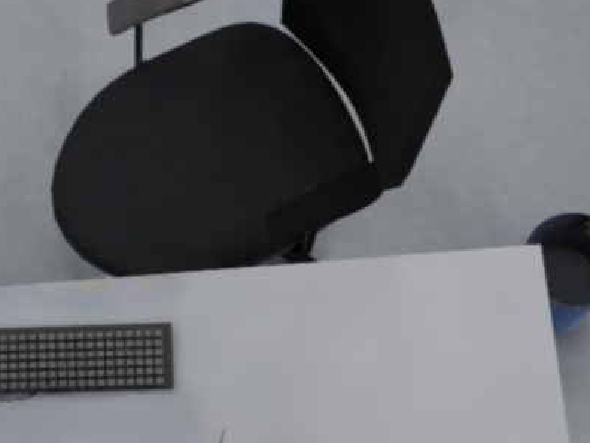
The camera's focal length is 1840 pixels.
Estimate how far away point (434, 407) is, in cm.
357.4
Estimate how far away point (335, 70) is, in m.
4.028
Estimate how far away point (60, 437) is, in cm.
358.7
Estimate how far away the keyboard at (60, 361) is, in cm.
370.8
